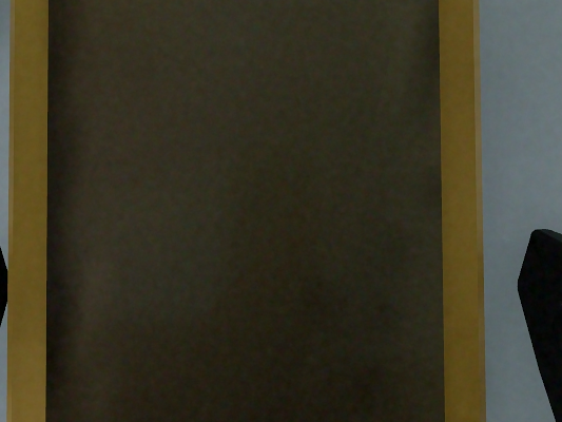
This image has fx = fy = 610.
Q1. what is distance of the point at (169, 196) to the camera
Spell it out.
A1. eighty-eight millimetres

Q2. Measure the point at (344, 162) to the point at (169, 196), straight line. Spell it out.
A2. twenty-six millimetres

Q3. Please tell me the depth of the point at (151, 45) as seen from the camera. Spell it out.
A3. eighty-nine millimetres

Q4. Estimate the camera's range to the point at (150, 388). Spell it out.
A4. eighty-seven millimetres

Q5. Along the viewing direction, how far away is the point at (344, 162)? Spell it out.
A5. eighty-nine millimetres

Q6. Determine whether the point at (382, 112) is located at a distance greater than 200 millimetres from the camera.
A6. no

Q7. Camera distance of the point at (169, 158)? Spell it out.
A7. eighty-eight millimetres

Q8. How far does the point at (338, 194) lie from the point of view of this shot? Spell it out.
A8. eighty-eight millimetres

